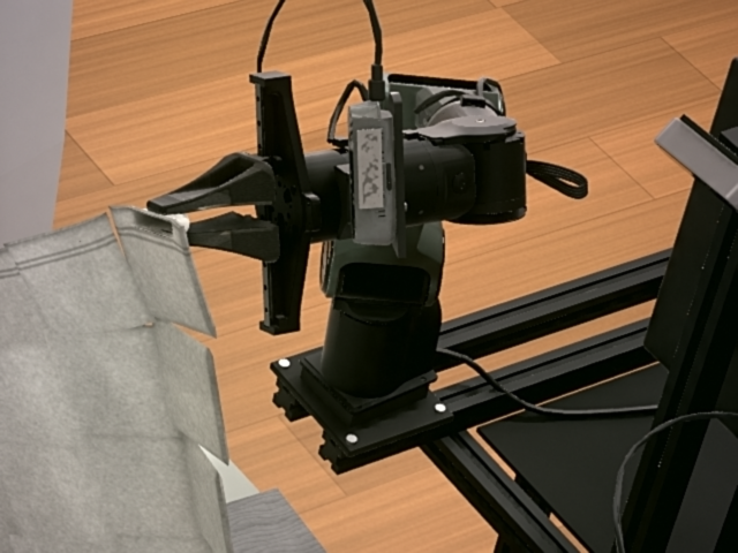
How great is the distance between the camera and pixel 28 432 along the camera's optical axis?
1872mm

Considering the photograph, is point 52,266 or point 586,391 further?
point 586,391

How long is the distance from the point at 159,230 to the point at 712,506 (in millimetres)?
872

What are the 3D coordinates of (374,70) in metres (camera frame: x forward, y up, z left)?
(1.683, 0.122, -0.003)

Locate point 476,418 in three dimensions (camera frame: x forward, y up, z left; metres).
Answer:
(2.479, -0.125, -0.094)

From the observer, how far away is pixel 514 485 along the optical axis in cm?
243.6

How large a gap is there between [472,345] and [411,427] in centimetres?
15.3

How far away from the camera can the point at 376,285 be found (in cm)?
232.2

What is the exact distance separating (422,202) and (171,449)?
0.754 feet

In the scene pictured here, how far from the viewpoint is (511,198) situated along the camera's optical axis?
1.817m

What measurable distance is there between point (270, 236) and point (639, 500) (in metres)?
0.608

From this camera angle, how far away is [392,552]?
3433 millimetres

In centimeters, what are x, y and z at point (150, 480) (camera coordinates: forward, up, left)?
(184.3, -13.3, 14.2)

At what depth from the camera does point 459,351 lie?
2.541m

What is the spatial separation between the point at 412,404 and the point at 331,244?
20.2 centimetres

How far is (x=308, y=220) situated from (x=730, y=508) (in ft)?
2.458

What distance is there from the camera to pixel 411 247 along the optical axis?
2.282 m

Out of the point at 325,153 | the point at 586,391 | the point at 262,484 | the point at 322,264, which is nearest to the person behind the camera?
the point at 325,153

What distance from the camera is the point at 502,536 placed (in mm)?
2424

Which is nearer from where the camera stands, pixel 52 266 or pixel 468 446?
pixel 52 266

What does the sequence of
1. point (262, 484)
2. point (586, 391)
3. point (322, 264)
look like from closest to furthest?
1. point (322, 264)
2. point (586, 391)
3. point (262, 484)

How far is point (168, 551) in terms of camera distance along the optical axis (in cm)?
186.8

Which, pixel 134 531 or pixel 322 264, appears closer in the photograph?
pixel 134 531
